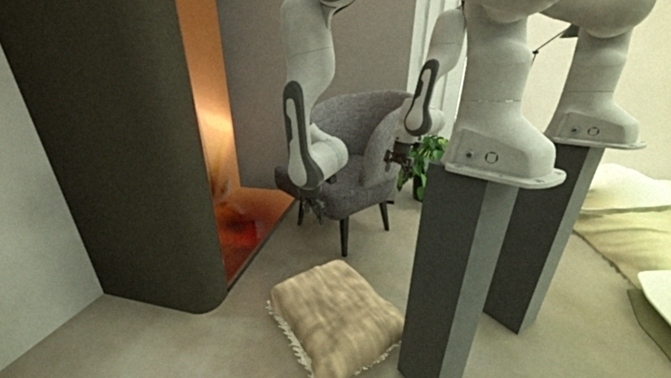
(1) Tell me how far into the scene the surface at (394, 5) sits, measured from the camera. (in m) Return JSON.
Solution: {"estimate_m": 1.69}
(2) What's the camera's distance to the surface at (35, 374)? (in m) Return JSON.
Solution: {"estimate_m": 0.81}
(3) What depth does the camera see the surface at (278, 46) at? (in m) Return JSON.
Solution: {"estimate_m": 1.87}
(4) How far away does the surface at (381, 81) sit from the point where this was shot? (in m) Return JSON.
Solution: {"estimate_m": 1.86}
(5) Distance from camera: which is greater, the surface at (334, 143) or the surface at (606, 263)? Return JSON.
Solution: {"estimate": "surface at (606, 263)"}
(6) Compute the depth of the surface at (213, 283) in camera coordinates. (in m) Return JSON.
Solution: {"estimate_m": 1.08}
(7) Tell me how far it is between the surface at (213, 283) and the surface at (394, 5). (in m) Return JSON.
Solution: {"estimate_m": 1.89}
